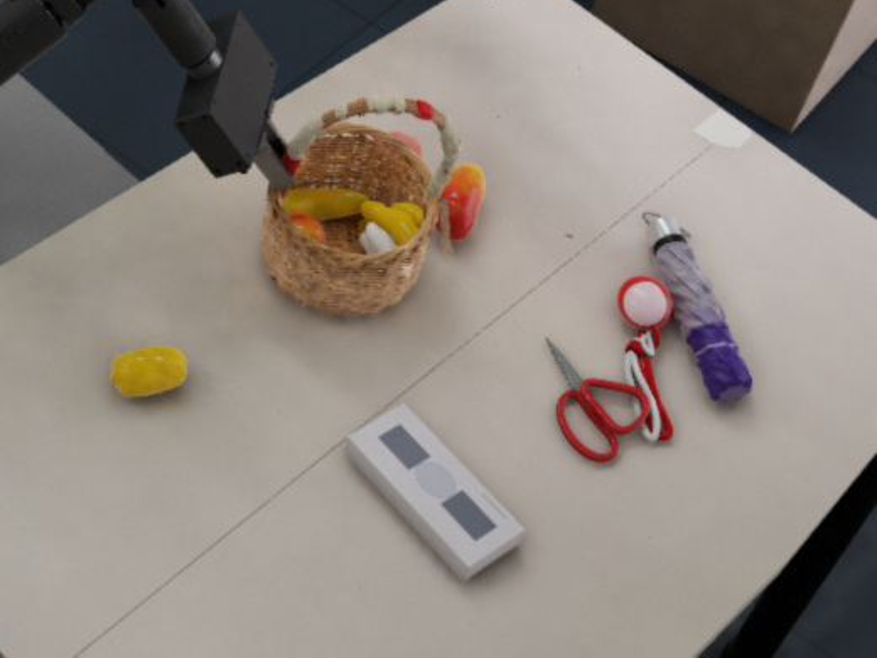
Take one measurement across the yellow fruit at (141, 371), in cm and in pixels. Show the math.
True span ≈ 8.2 cm
Edges: (109, 378), (186, 362)
Apparent span = √((186 − 109)² + (378 − 362)²) = 79 px
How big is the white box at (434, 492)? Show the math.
True span ≈ 19.1 cm
Edges: (369, 423), (496, 558)
Apparent span = √((496 − 369)² + (558 − 423)²) = 185 px
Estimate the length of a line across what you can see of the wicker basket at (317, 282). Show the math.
True span ≈ 20.5 cm
Edges: (266, 198), (448, 210)
Apparent span = √((448 − 266)² + (210 − 198)²) = 182 px
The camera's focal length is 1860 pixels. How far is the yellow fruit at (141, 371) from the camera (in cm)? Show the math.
Distance = focal length × true span ÷ apparent span = 1860 × 8.2 ÷ 79 = 193.1 cm
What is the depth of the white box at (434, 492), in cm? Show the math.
Distance = focal length × true span ÷ apparent span = 1860 × 19.1 ÷ 185 = 192.0 cm
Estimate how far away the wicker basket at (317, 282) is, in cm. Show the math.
Distance = focal length × true span ÷ apparent span = 1860 × 20.5 ÷ 182 = 209.5 cm
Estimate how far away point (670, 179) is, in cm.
223.7
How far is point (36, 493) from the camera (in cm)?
185.8
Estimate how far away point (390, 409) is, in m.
1.973
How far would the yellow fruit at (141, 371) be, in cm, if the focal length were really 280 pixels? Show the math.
Distance = focal length × true span ÷ apparent span = 280 × 8.2 ÷ 79 = 29.1 cm
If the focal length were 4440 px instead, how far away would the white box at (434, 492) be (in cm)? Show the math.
Distance = focal length × true span ÷ apparent span = 4440 × 19.1 ÷ 185 = 458.4 cm
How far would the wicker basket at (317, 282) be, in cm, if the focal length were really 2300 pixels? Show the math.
Distance = focal length × true span ÷ apparent span = 2300 × 20.5 ÷ 182 = 259.1 cm
